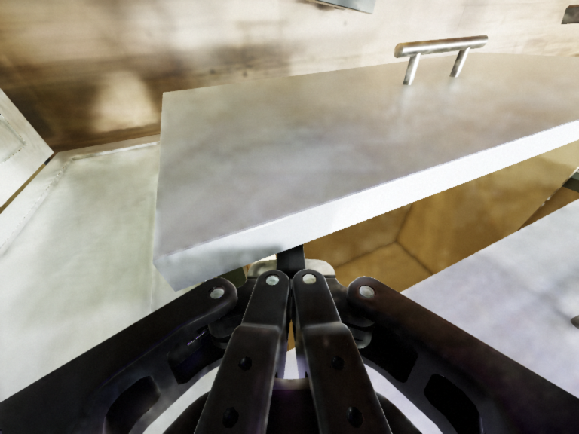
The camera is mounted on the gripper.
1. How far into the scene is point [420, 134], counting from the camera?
That's 132 millimeters.
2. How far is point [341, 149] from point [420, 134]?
About 55 millimeters, straight-line.
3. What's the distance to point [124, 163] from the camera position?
Depth: 450 millimeters.
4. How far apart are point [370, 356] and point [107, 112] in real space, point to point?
I'd say 809 millimeters.
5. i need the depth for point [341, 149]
Approximately 121 millimeters.
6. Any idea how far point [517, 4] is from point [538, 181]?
Around 1156 millimeters, point to point.
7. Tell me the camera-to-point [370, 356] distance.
Depth: 72 millimeters.
